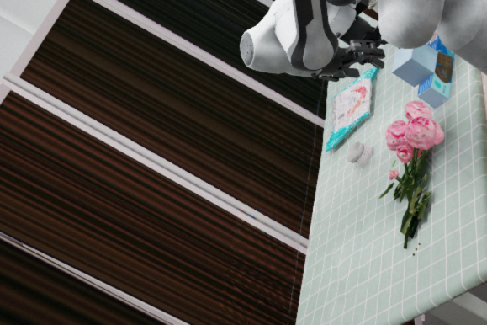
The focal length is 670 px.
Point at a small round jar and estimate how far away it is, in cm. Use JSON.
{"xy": [354, 157], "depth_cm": 180.9}
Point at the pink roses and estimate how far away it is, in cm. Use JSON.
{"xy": [409, 141], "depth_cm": 151.2}
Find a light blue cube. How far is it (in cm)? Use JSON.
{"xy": [420, 65], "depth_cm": 159.7}
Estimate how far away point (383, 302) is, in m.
1.408
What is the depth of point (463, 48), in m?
1.233
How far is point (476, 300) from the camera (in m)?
1.576
